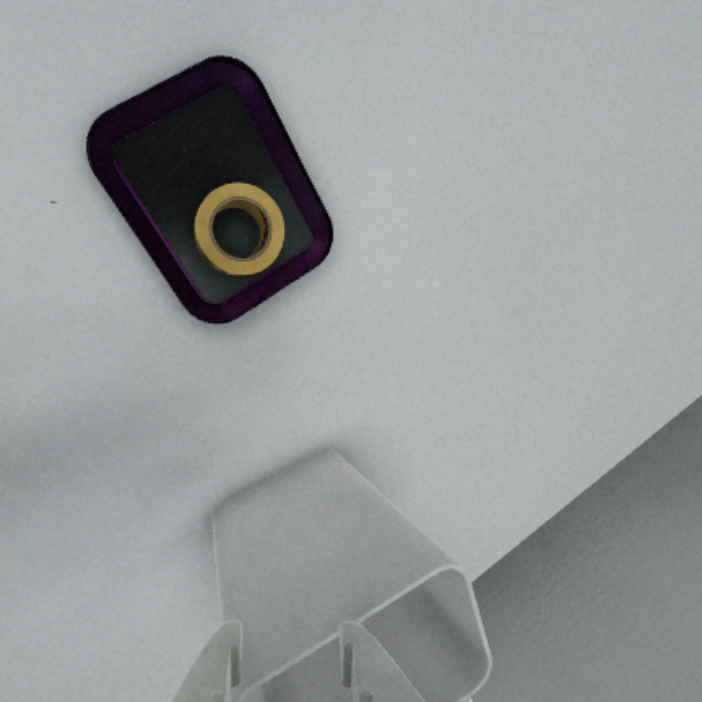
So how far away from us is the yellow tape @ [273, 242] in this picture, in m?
0.166 m
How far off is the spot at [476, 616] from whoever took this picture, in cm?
15.6 cm
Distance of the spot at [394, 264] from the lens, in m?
0.226 m
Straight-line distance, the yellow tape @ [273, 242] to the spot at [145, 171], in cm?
6.9 cm
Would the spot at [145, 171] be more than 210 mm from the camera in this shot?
no
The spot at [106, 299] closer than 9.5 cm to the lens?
no
